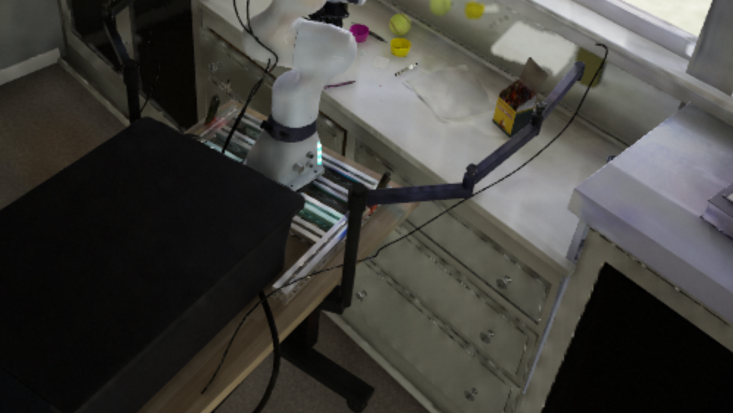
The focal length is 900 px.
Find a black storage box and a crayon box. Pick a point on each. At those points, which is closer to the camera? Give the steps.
Black storage box: pixel (182, 222), depth: about 175.9 cm
Crayon box: pixel (531, 80), depth: about 224.0 cm
Comparison: 175.9 < 224.0
Closer to the camera: black storage box
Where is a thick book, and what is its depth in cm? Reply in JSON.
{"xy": [719, 207], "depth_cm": 173.9}
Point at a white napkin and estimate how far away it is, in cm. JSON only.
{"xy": [456, 102], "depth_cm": 238.3}
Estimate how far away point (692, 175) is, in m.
1.879
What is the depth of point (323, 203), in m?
2.134
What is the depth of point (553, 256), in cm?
197.6
